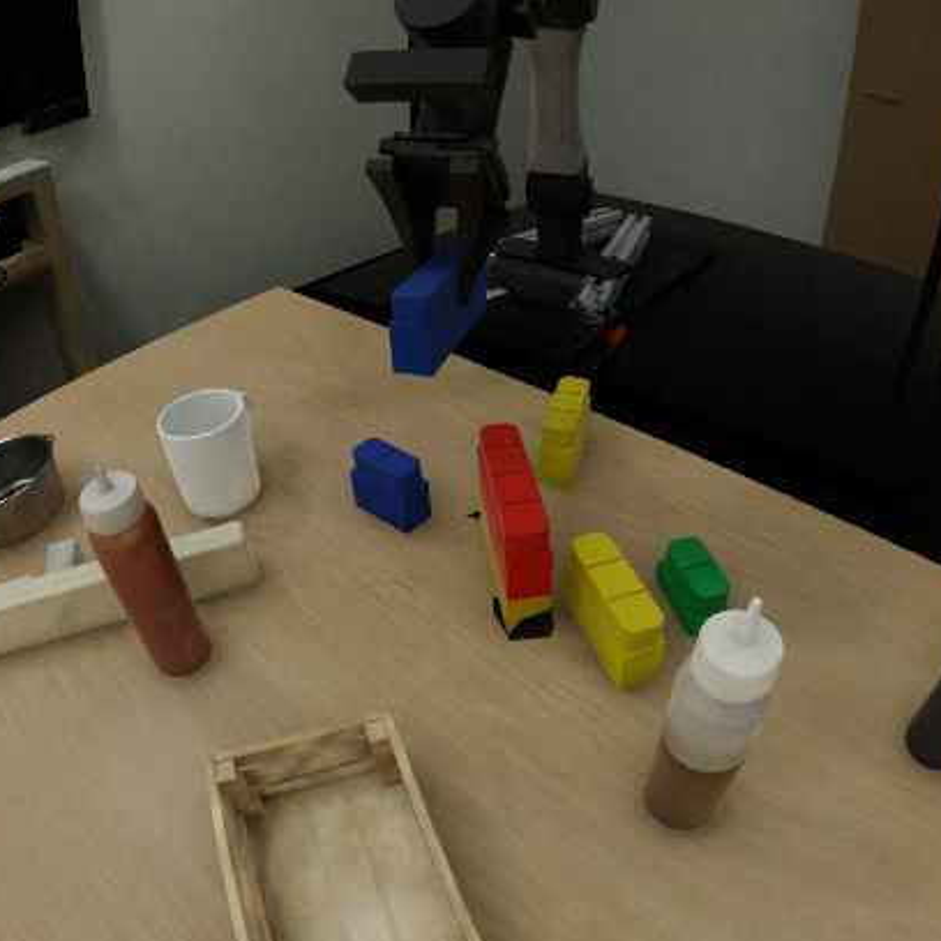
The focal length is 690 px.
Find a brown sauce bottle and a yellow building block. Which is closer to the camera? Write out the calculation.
Brown sauce bottle: at (704, 741), depth ~ 30.0 cm
Yellow building block: at (614, 640), depth ~ 43.2 cm
Comparison: 30.0 < 43.2
Answer: brown sauce bottle
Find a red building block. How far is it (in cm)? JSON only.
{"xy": [503, 455], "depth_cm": 48.5}
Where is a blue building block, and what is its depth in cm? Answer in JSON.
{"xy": [420, 310], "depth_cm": 44.0}
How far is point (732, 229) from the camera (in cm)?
129.6
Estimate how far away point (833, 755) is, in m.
0.40
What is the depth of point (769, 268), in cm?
112.2
